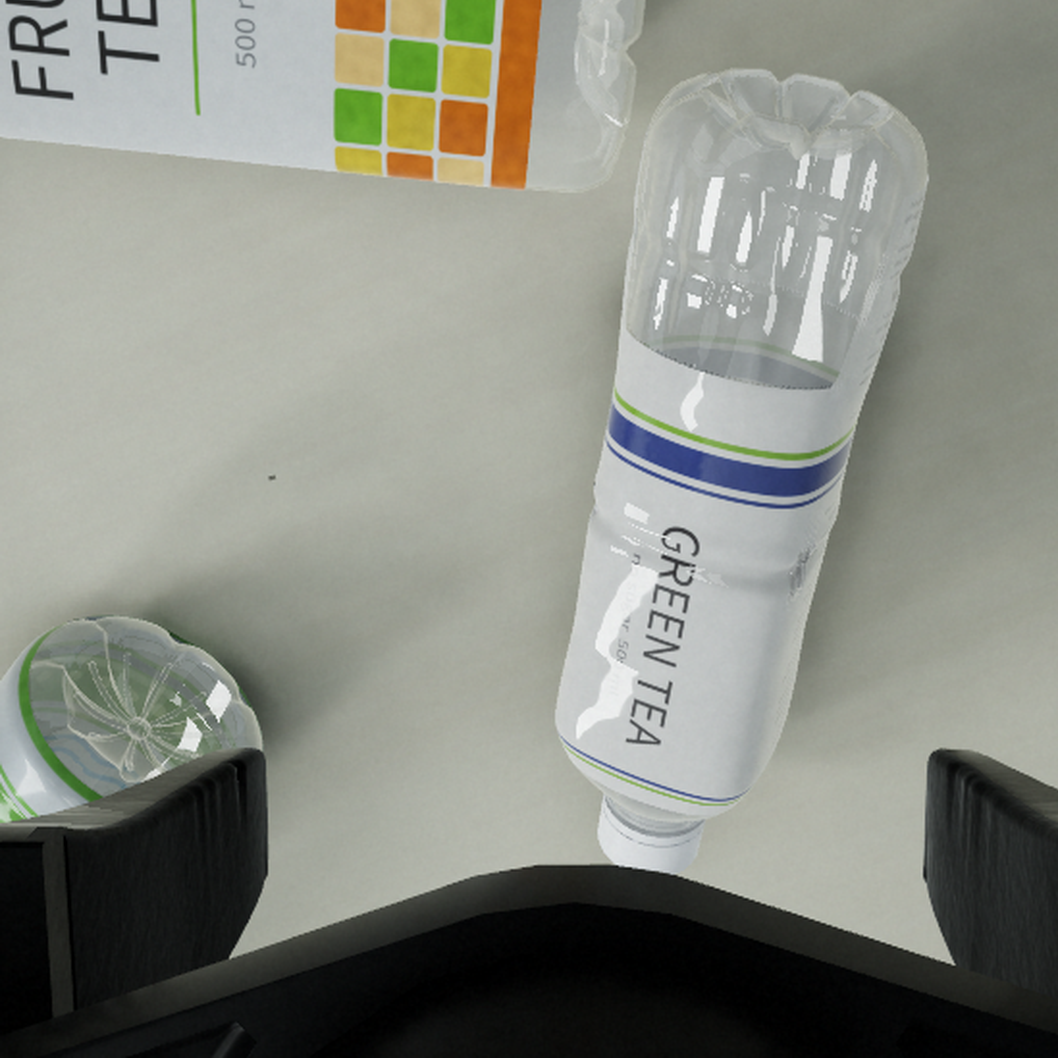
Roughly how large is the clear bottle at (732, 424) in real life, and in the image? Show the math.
Real size ≈ 19.5 cm
Edge pixels: (652, 830), (803, 73)
Apparent size = sqrt((803 - 652)^2 + (830 - 73)^2) = 772 px
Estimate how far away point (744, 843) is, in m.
0.436
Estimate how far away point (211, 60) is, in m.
0.247
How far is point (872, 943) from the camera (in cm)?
11.4
